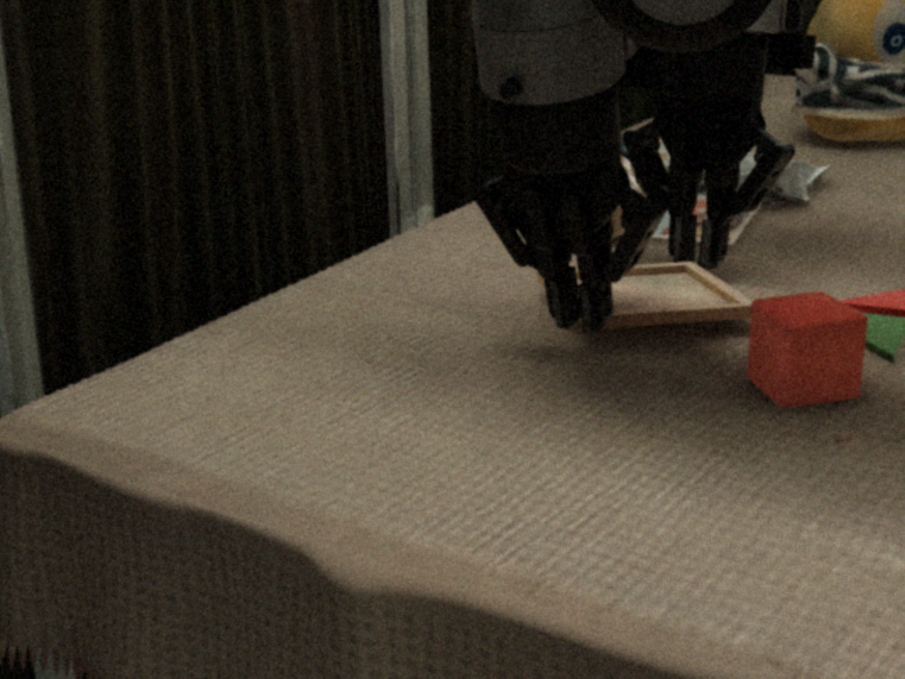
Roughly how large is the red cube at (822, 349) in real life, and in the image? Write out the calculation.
Actual size ≈ 7.1 cm
Endpoints: (748, 349), (864, 349)
Size in pixels = 864 - 748 = 116 px
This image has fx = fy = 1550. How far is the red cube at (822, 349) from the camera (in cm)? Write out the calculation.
Distance from the camera = focal length · actual size / size in pixels = 1550 · 7.1 / 116 = 94.9 cm
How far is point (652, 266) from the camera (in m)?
1.152
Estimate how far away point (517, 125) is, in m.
0.934
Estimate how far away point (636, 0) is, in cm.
78.5
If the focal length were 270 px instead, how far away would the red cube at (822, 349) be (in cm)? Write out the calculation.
Distance from the camera = focal length · actual size / size in pixels = 270 · 7.1 / 116 = 16.5 cm
